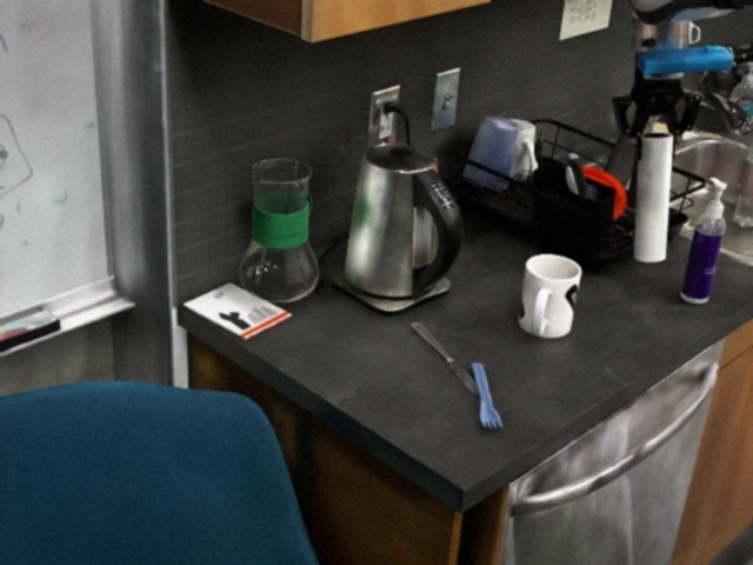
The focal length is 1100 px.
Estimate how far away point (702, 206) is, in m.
2.525
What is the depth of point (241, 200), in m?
1.769
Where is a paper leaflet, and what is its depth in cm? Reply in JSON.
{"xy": [252, 311], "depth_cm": 174.0}
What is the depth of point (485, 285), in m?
1.871
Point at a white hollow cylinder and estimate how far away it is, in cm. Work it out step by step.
Pixel: (652, 168)
Edges: (648, 262), (656, 132)
Span in the image = √((656 - 648)² + (262 - 132)²) = 130 px
True span ≈ 21.1 cm
Depth = focal length · true span / span in the image = 1100 · 21.1 / 130 = 178.5 cm
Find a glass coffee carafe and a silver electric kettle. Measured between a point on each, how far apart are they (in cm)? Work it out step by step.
Glass coffee carafe: at (293, 271), depth ≈ 174.4 cm
Silver electric kettle: at (386, 191), depth ≈ 169.7 cm
Gap across the image ≈ 19.2 cm
Depth gap = 174.4 - 169.7 = 4.7 cm
Distance = √(gap across the image² + depth gap²) = √(19.2² + 4.7²) = 19.8 cm
